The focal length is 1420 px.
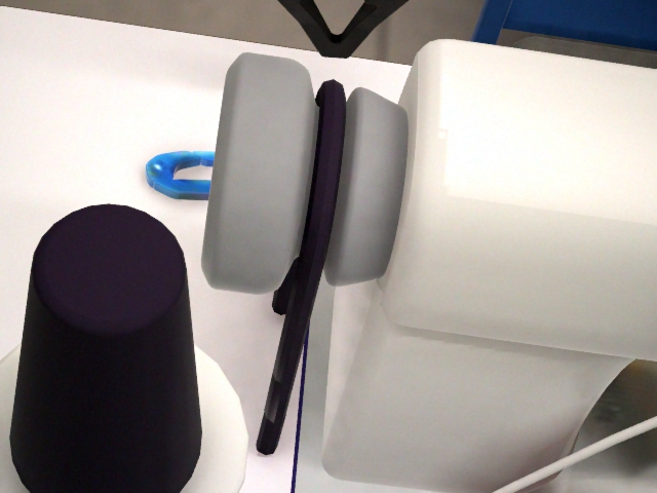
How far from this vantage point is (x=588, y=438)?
0.689 meters

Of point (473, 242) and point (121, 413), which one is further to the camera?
point (473, 242)

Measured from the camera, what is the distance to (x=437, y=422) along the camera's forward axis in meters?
0.609

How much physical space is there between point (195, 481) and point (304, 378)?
0.244 meters

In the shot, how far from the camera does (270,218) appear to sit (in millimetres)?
506

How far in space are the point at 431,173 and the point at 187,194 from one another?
251mm

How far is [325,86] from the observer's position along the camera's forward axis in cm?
53.4

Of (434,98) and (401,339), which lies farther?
(401,339)

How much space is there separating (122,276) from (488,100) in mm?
201

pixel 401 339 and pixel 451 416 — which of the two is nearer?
pixel 401 339

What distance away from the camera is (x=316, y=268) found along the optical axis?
52.9 cm

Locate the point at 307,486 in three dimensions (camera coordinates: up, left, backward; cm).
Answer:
(-11.1, 1.0, -65.6)

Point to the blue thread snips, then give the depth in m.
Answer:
(192, 189), 0.723 m

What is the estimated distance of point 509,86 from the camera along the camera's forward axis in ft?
1.693

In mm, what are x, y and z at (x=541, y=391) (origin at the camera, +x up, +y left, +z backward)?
(-59, -87, -581)

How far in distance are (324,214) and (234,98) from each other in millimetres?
53

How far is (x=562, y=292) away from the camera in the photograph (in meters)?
0.515

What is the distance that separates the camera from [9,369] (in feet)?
1.487
